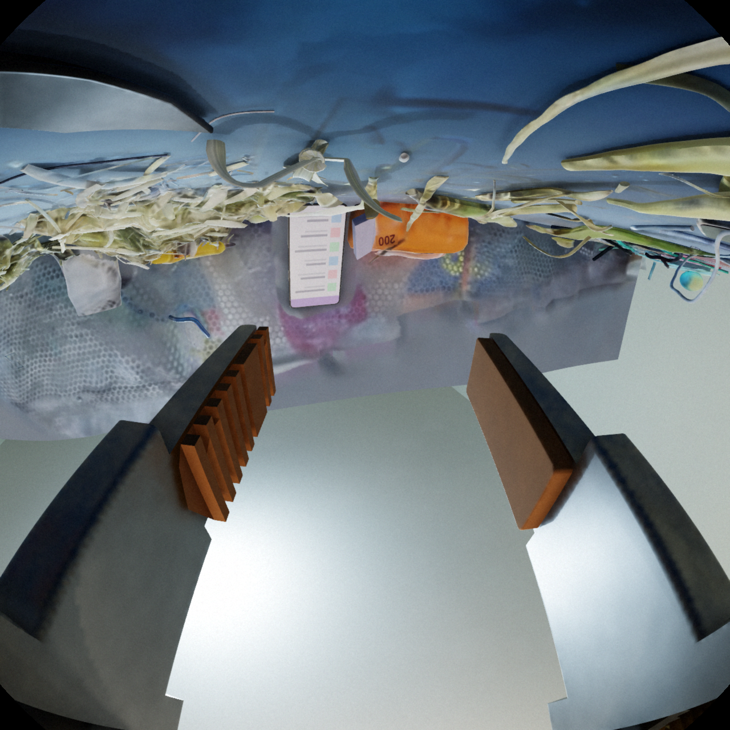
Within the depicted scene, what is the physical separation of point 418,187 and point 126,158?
24.6cm

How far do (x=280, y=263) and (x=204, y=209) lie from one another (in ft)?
0.73

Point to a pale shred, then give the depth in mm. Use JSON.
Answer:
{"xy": [72, 183], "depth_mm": 93}

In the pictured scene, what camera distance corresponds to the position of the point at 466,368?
2.059 ft

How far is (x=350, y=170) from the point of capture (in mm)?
129

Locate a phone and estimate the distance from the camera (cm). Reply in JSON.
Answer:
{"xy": [305, 247], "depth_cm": 43.5}

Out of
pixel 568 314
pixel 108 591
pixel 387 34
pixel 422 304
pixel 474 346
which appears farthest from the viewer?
pixel 568 314

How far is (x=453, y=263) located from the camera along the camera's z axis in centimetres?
56.2

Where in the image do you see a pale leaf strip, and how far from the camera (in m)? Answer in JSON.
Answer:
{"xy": [656, 157], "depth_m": 0.070}

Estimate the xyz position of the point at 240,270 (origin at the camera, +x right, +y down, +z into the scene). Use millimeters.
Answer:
(-186, -141, 461)

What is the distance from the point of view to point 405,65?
2.50 inches

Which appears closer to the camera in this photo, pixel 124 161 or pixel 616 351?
pixel 124 161

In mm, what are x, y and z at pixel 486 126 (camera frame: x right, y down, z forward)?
(49, -96, 105)

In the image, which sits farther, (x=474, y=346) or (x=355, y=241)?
(x=474, y=346)

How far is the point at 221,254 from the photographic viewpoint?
0.44m

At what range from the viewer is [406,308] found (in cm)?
56.6

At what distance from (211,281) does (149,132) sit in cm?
40.1

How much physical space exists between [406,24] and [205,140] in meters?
0.11

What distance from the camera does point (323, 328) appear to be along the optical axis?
53.8 cm

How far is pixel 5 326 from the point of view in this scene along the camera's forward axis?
0.31 m

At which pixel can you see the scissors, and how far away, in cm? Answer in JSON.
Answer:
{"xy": [100, 101], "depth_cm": 4.4}
